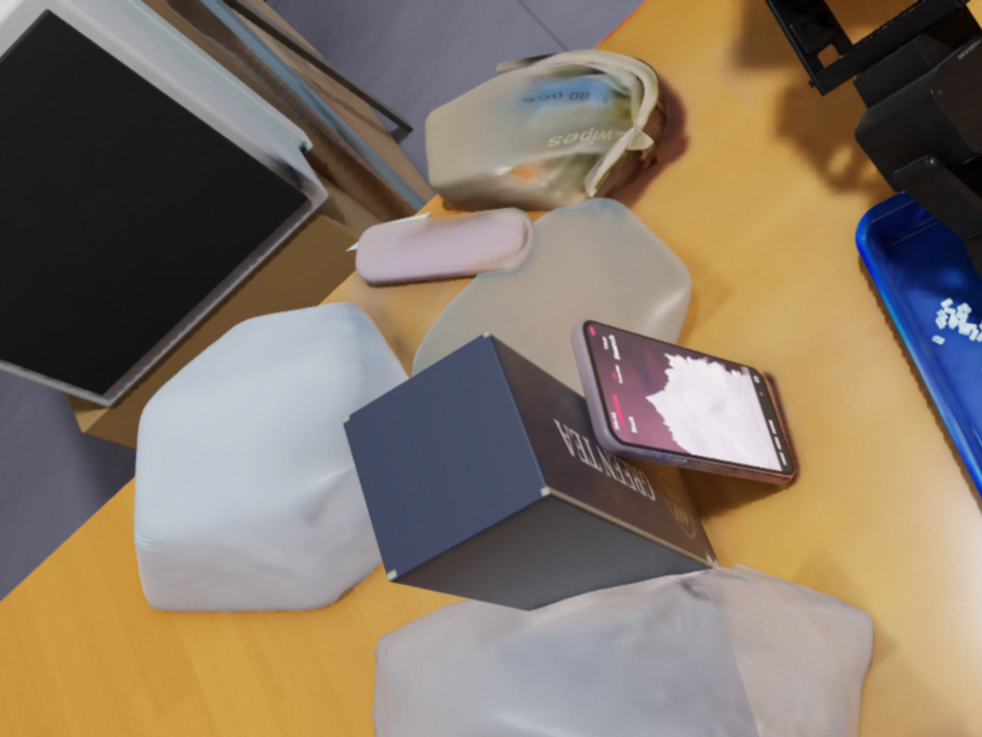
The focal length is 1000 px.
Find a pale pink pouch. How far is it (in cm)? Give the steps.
Position in the image: (409, 258)
Edges: (440, 216), (448, 276)
Size in the image = √((448 − 440)² + (276 − 216)²) = 61 px
Real size ≈ 4.7 cm
Depth = focal length × real size ÷ size in the image = 1000 × 4.7 ÷ 61 = 77.0 cm
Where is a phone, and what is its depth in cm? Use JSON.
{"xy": [689, 413], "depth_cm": 55.1}
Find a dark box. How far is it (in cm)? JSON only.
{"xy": [511, 486], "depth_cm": 40.8}
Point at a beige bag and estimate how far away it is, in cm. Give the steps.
Position in the image: (493, 144)
Edges: (426, 154), (665, 111)
Size in the image = √((665 − 426)² + (154 − 111)²) = 243 px
Real size ≈ 18.0 cm
Depth = focal length × real size ÷ size in the image = 1000 × 18.0 ÷ 243 = 74.1 cm
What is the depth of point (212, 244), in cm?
110.8
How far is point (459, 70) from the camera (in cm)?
183.4
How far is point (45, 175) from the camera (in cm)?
94.5
